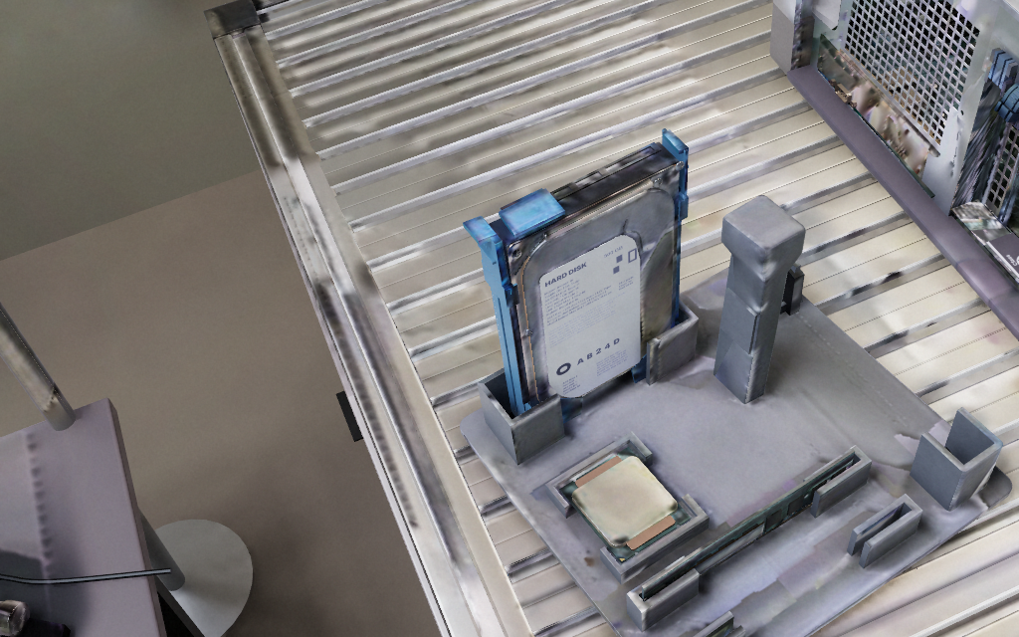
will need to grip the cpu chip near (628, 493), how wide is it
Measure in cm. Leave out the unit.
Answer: 4.4
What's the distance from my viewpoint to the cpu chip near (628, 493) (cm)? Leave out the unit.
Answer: 59.3
